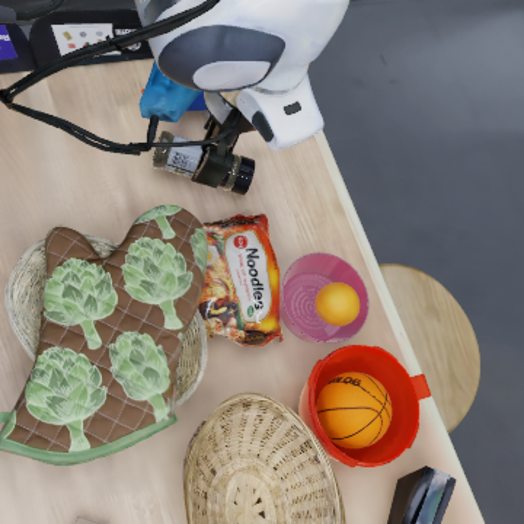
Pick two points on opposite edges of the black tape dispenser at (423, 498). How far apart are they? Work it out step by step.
Actual size ~ 6.6 cm
Endpoints: (394, 491), (448, 504)
Apparent size = sqrt((448 - 394)**2 + (504 - 491)**2) = 56 px
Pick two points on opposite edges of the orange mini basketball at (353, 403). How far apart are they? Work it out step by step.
Actual size ~ 8.6 cm
Endpoints: (353, 372), (353, 447)
Apparent size = 447 - 372 = 75 px
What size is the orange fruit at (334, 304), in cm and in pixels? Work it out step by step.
Actual size ~ 5.5 cm
Endpoints: (314, 304), (359, 304)
Apparent size = 359 - 314 = 45 px
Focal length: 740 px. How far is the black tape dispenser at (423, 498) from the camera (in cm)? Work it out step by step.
Distance from the camera = focal length * actual size / apparent size = 740 * 6.6 / 56 = 87.2 cm
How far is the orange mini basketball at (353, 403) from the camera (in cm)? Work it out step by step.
Distance from the camera = focal length * actual size / apparent size = 740 * 8.6 / 75 = 84.9 cm
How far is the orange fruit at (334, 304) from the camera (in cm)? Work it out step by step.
Distance from the camera = focal length * actual size / apparent size = 740 * 5.5 / 45 = 90.4 cm
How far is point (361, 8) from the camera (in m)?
2.58
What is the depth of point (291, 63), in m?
0.68
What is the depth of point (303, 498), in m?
0.83
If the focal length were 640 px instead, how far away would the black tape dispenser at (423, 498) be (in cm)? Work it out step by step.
Distance from the camera = focal length * actual size / apparent size = 640 * 6.6 / 56 = 75.4 cm
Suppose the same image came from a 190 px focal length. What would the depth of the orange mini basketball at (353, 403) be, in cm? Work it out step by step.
Distance from the camera = focal length * actual size / apparent size = 190 * 8.6 / 75 = 21.8 cm
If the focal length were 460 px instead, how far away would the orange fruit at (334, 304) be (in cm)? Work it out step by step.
Distance from the camera = focal length * actual size / apparent size = 460 * 5.5 / 45 = 56.2 cm
